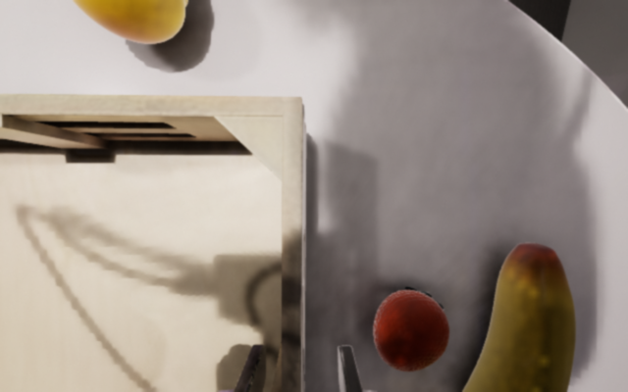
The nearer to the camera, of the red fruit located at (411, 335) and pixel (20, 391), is the red fruit located at (411, 335).
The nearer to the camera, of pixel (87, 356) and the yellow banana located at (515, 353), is the yellow banana located at (515, 353).
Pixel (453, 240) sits 14.8 cm from the camera.
